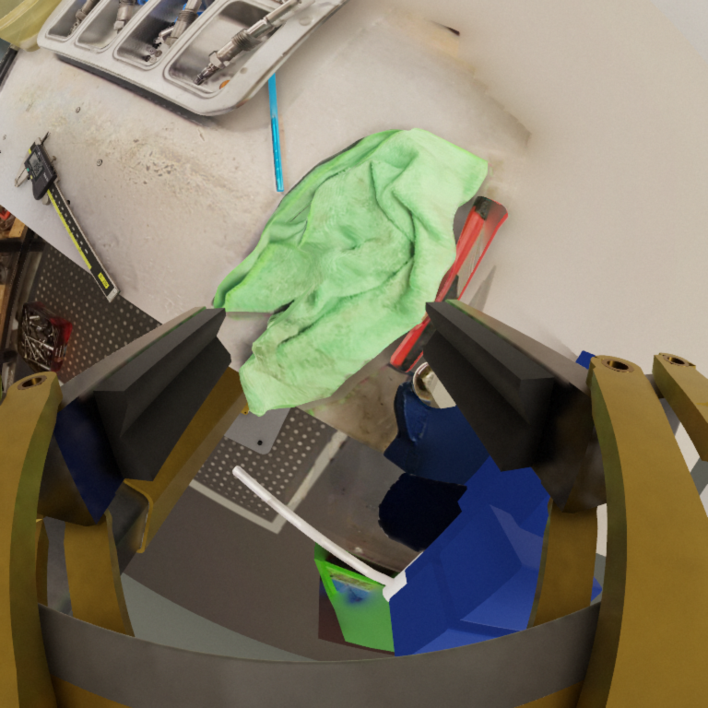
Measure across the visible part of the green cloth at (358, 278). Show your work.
Actual span ~ 13.9 cm
Edges: (272, 215), (419, 323)
Span in pixels = sqrt((419 - 272)**2 + (323 - 215)**2) = 182 px
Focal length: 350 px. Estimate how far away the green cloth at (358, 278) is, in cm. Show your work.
Distance from the camera = focal length * actual span / span in pixels = 350 * 13.9 / 182 = 26.7 cm
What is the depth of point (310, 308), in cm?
26.1
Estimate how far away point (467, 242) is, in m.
0.246
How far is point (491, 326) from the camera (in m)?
0.085
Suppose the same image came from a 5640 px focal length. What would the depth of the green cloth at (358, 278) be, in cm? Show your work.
Distance from the camera = focal length * actual span / span in pixels = 5640 * 13.9 / 182 = 430.7 cm
